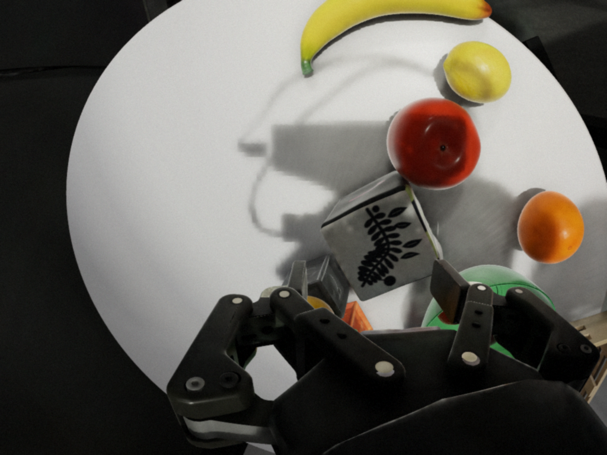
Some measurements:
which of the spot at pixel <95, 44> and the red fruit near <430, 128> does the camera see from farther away The spot at pixel <95, 44>
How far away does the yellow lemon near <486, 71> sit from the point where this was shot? Approx. 16.4 centimetres
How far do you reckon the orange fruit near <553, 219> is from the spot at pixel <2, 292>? Approx. 96.6 centimetres
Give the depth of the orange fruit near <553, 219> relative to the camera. Approx. 18.5 centimetres
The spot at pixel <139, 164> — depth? Approx. 35.1 centimetres
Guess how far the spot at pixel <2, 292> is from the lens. Approx. 41.0 centimetres
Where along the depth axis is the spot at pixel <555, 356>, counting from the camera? Approx. 6.2 centimetres
